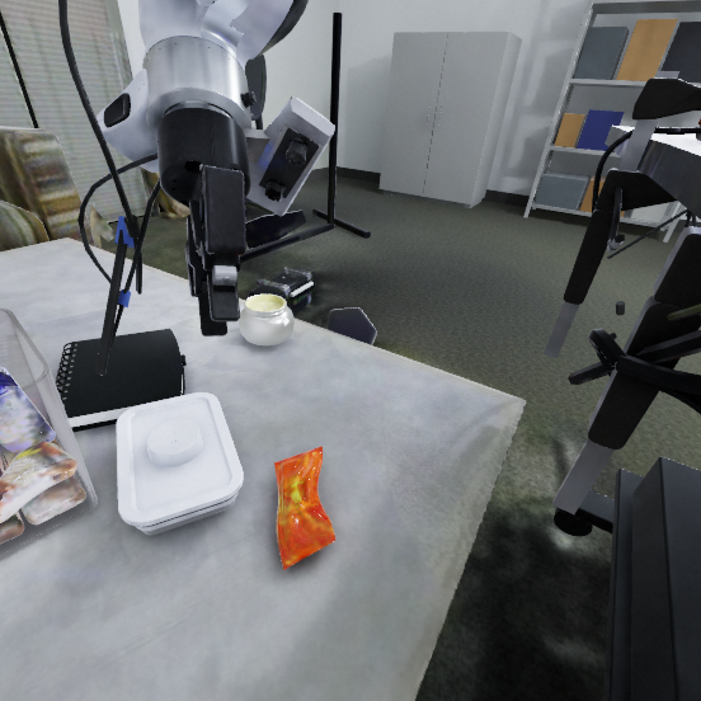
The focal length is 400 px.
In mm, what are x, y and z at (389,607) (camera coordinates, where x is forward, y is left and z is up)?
(305, -30, -204)

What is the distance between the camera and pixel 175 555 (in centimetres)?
32.9

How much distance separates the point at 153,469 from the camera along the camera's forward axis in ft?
1.191

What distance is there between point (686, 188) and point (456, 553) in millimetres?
315

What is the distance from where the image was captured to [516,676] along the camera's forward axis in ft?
2.091

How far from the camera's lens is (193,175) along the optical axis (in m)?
0.327

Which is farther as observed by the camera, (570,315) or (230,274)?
(570,315)

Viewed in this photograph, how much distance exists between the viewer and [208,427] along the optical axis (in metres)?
0.414

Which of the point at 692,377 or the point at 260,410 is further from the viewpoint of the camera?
the point at 260,410

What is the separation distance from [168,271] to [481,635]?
1.958m

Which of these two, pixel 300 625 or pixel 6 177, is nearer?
pixel 300 625

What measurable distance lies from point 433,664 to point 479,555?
0.236 m

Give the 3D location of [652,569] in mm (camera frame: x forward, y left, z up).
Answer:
(524, -402, -294)

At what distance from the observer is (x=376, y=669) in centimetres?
26.9

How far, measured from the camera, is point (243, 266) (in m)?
2.111

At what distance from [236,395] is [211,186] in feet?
0.970

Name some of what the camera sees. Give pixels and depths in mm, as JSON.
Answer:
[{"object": "orange snack bag", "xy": [301, 517], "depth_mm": 339}, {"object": "white lid", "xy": [186, 478], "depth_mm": 357}, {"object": "silver candle jar", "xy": [266, 319], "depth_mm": 596}]

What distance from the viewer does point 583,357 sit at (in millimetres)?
1529
